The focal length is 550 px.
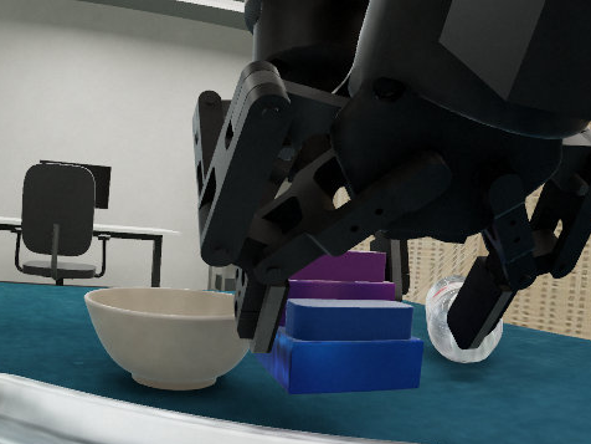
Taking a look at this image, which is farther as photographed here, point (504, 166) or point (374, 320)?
point (374, 320)

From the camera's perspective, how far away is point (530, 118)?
0.126 meters

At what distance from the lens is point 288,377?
21.8 centimetres

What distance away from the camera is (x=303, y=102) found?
0.489 feet

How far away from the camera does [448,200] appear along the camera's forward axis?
0.172 metres

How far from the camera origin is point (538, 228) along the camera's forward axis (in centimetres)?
21.5

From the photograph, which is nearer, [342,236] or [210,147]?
[342,236]

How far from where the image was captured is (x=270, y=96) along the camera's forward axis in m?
0.138

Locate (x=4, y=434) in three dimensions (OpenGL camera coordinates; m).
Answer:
(-0.131, -0.096, -0.213)

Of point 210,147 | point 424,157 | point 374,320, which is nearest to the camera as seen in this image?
point 424,157

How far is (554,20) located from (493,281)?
6.25 inches

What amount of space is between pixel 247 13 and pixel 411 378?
22.1 cm

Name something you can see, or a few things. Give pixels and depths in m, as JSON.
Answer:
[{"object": "cream bowl", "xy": [155, 355], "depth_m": 0.298}]

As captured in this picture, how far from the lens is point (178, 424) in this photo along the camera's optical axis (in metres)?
0.223

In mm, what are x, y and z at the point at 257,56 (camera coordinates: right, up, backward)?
(-21, 89, -289)

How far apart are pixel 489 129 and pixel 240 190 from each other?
76 millimetres

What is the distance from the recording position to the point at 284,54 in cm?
27.2

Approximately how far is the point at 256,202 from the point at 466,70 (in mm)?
69
